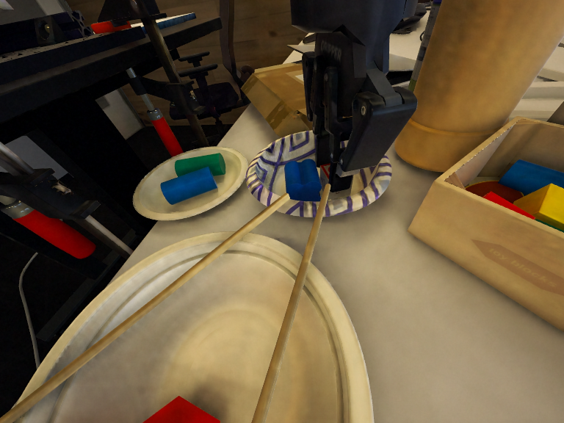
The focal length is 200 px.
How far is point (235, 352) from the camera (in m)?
0.139
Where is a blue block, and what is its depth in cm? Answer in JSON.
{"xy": [177, 192], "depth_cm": 24.1}
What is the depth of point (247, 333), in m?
0.146
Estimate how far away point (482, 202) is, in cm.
12.8
